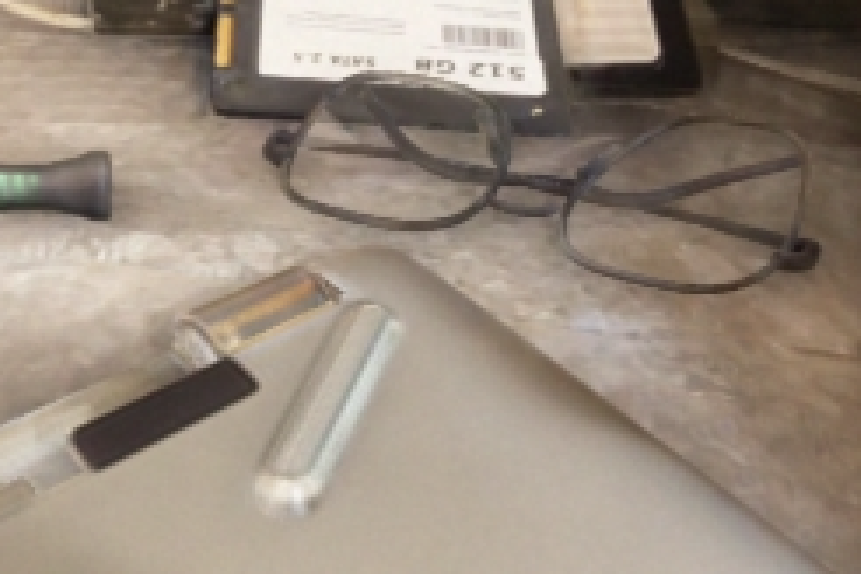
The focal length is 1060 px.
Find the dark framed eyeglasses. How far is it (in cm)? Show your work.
Position in the image: (442, 169)
Edge pixels: (262, 144), (804, 217)
Apparent span = sqrt((804 - 262)^2 + (217 - 144)^2) = 547 px
Actual span: about 13.3 cm
Distance = focal length * actual span / apparent span = 1060 * 13.3 / 547 = 25.8 cm
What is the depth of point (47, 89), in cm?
28.4
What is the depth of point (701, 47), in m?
0.36
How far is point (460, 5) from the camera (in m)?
0.31
